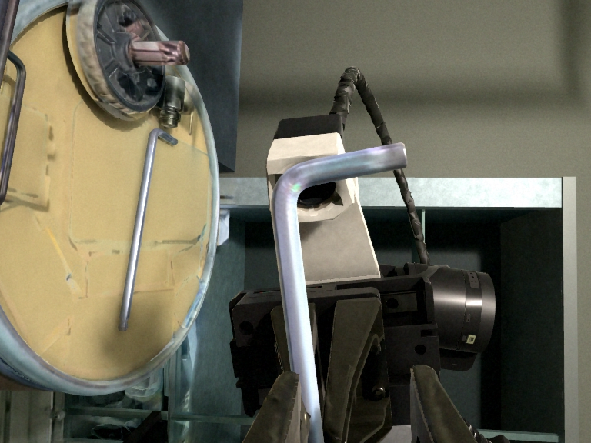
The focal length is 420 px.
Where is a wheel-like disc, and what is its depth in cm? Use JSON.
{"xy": [136, 58], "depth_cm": 39.3}
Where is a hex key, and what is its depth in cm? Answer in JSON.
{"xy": [348, 168], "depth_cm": 10.8}
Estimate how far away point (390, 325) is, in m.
0.212
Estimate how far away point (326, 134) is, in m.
0.173
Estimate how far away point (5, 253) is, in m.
0.304
